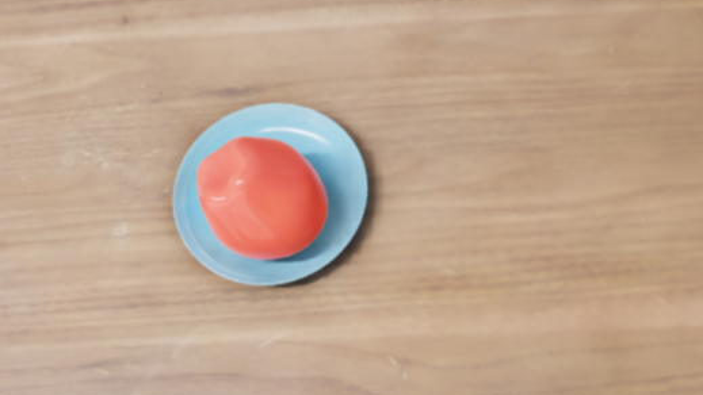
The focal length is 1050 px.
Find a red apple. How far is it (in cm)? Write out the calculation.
Pixel: (264, 191)
Edge pixels: (225, 143), (297, 251)
Apparent size = √((297 − 225)² + (251 − 143)²) = 130 px
Real size ≈ 6.2 cm
Depth = focal length × real size / apparent size = 1050 × 6.2 / 130 = 50.1 cm
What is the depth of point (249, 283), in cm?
51.0
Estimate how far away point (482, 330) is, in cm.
50.5
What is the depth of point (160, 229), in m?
0.539
